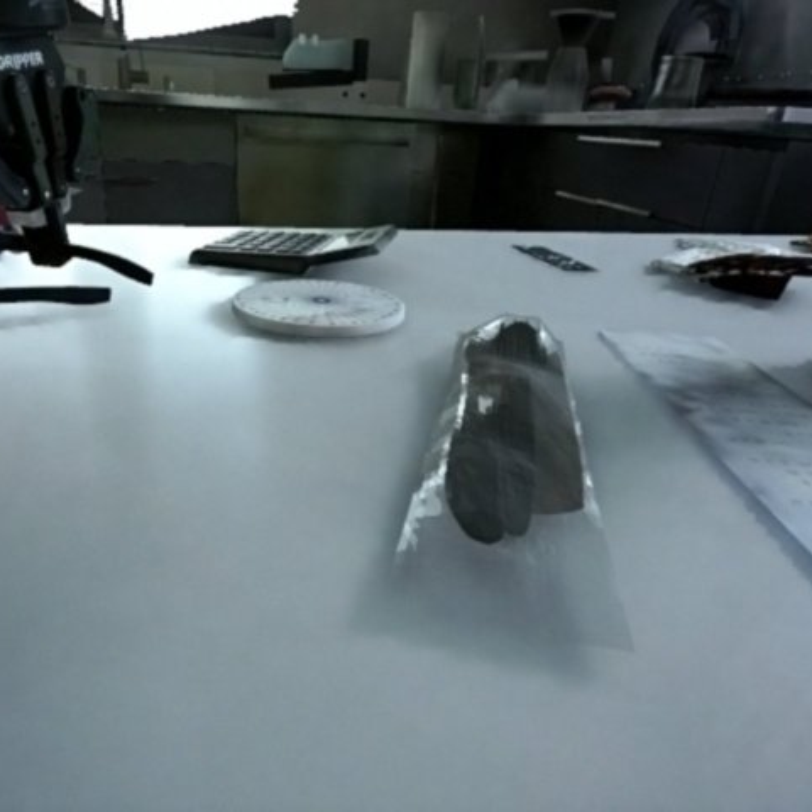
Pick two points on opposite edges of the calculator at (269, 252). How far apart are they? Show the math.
Actual size ≈ 14.7 cm
Edge pixels: (189, 255), (383, 248)
Size in the image = sqrt((383 - 189)^2 + (255 - 248)^2) = 194 px
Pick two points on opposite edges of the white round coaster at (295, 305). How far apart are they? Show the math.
Actual size ≈ 10.0 cm
Edge pixels: (231, 308), (403, 308)
Size in the image = 403 - 231 = 172 px
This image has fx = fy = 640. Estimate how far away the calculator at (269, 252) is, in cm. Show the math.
Depth = focal length * actual size / size in the image = 640 * 14.7 / 194 = 48.5 cm
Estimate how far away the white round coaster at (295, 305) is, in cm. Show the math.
Depth = focal length * actual size / size in the image = 640 * 10.0 / 172 = 37.2 cm
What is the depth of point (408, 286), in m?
0.46
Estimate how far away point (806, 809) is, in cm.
11.7
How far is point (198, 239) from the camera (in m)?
0.59
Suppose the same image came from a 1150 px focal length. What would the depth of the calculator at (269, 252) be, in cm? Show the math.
Depth = focal length * actual size / size in the image = 1150 * 14.7 / 194 = 87.1 cm
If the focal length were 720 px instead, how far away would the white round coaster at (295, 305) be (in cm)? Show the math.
Depth = focal length * actual size / size in the image = 720 * 10.0 / 172 = 41.9 cm
